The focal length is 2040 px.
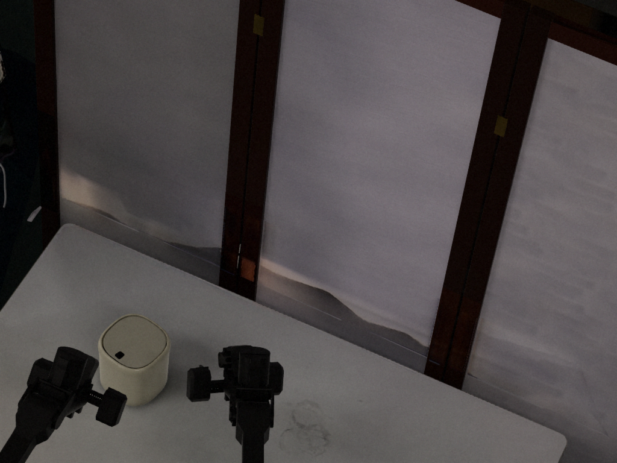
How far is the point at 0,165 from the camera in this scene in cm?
486.7

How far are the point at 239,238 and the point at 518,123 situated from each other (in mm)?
864

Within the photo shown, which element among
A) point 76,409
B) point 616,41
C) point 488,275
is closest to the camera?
point 616,41

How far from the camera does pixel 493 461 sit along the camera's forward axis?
414.0 centimetres

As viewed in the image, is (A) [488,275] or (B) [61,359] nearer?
(B) [61,359]

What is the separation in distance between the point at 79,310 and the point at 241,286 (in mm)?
392

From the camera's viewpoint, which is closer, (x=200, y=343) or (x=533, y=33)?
(x=533, y=33)

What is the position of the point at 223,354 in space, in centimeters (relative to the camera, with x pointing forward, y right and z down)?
(383.3, -15.9, 23.1)

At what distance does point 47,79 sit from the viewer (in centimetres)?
427.9

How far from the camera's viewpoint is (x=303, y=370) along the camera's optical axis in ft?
13.915

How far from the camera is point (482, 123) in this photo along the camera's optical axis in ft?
12.334

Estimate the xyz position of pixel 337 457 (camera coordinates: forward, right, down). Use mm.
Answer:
(4117, 59, 455)

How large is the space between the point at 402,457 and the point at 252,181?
641 mm

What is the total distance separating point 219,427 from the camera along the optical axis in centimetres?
413.8

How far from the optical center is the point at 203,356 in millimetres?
4243

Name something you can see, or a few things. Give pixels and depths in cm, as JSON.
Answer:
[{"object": "white trash can", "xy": [143, 385], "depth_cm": 409.7}]

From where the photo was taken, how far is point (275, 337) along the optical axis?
4288mm

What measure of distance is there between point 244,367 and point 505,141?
0.636 metres
